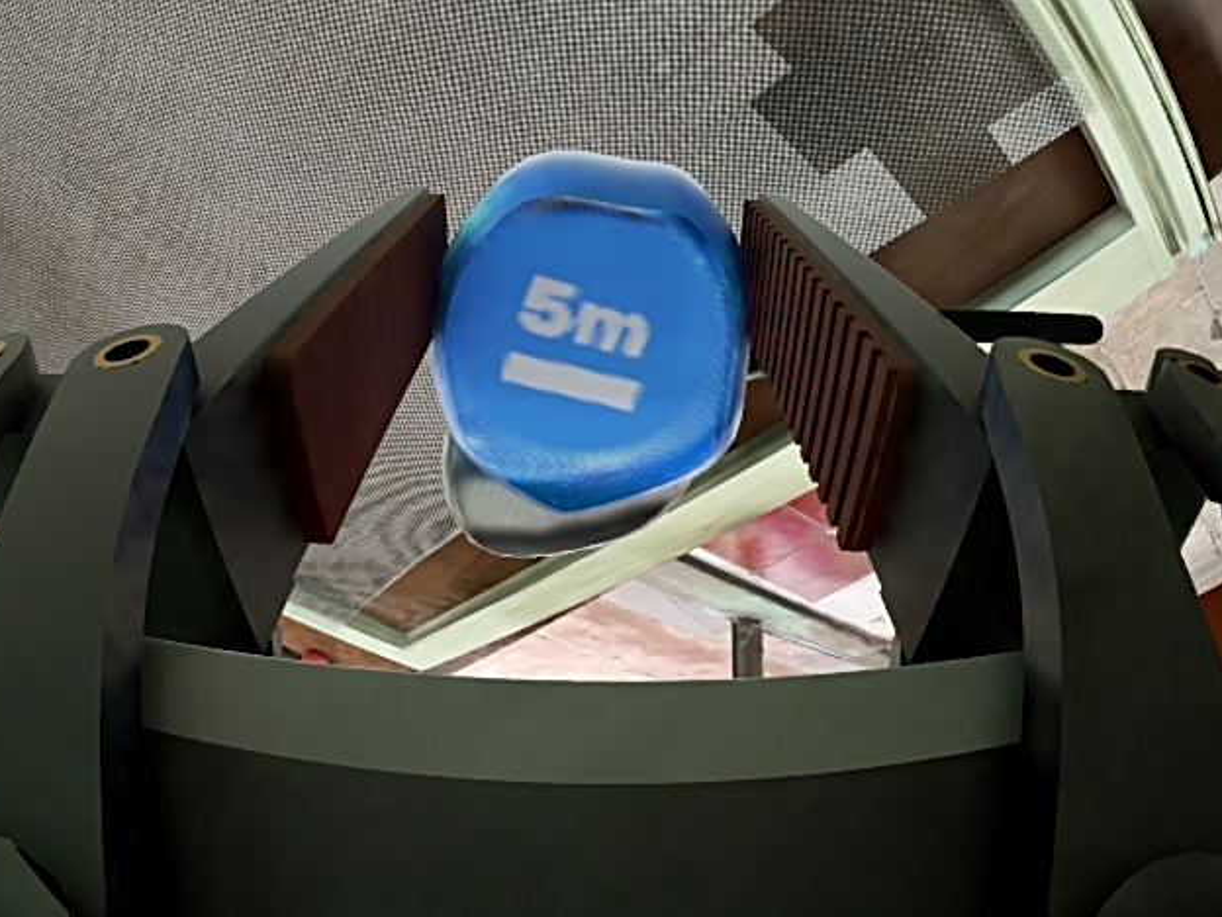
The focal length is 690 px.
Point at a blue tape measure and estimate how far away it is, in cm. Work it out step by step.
Pixel: (584, 369)
Edges: (430, 367), (751, 329)
Size in the image = sqrt((751 - 430)^2 + (367 - 329)^2) = 323 px
Actual size: about 5.4 cm
Depth = focal length * actual size / size in the image = 690 * 5.4 / 323 = 11.5 cm
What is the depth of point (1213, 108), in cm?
19.7
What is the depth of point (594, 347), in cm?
11.1
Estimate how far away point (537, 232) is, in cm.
10.2
